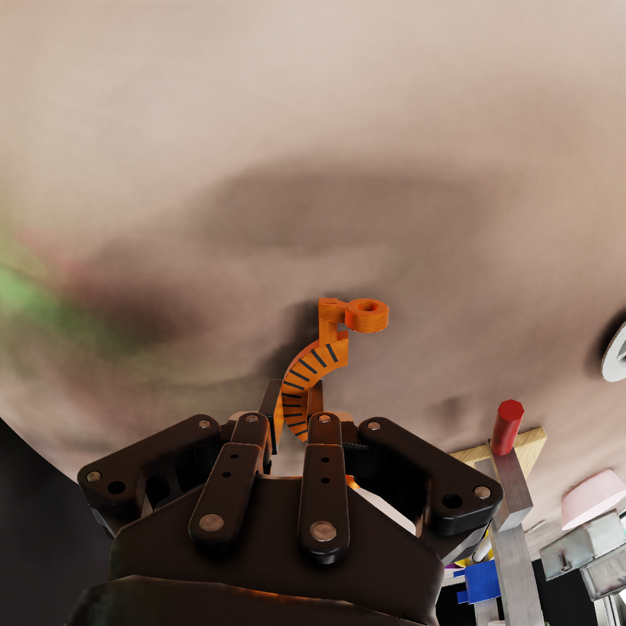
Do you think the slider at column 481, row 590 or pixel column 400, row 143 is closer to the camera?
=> Pixel column 400, row 143.
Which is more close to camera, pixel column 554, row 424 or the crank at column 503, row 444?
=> The crank at column 503, row 444.
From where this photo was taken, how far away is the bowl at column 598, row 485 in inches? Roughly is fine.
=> 11 inches.
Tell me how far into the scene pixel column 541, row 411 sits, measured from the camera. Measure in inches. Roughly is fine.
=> 8 inches.
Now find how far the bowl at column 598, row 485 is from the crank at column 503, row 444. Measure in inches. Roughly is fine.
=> 13 inches.
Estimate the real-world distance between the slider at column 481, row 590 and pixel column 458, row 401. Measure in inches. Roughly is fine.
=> 9 inches.
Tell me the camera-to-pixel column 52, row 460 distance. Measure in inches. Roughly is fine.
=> 13 inches.
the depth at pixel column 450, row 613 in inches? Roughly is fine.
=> 31 inches.
